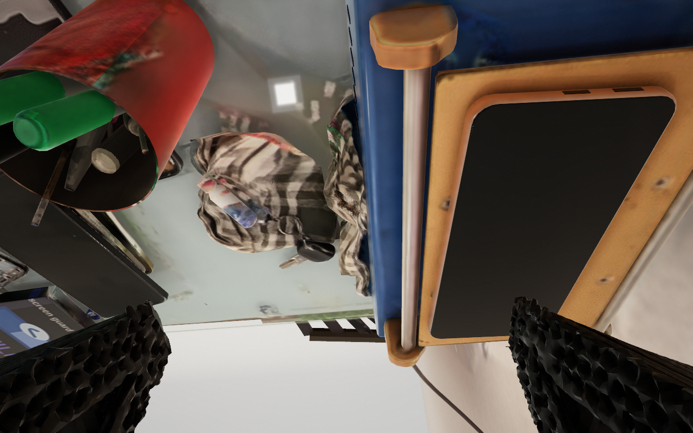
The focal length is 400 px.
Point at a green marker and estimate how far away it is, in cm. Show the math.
Pixel: (59, 118)
Edges: (62, 98), (74, 137)
Apparent size = √((74 - 62)² + (137 - 98)²) = 41 px
Real size ≈ 1.3 cm
Depth = focal length · real size / apparent size = 400 · 1.3 / 41 = 12.7 cm
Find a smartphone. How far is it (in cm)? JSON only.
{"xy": [568, 162], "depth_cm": 15.6}
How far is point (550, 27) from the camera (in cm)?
15.5
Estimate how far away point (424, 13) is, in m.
0.144
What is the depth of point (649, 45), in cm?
16.1
